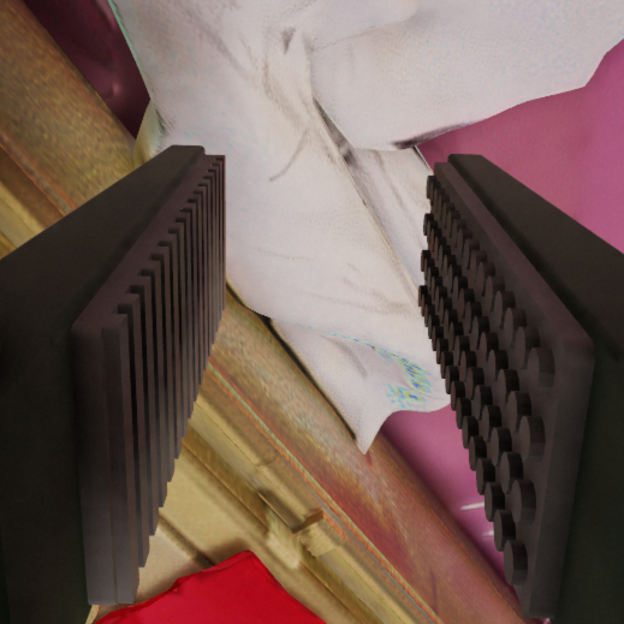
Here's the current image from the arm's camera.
Seen from the camera, of the spot at pixel 373,107 and the spot at pixel 66,375 the further one is the spot at pixel 373,107.
The spot at pixel 52,231 has a depth from the camera of 0.073 m.
The spot at pixel 249,513 is at a depth of 0.182 m.
Ranking the spot at pixel 85,204 and the spot at pixel 274,160 by depth, the farther comes out as the spot at pixel 274,160.
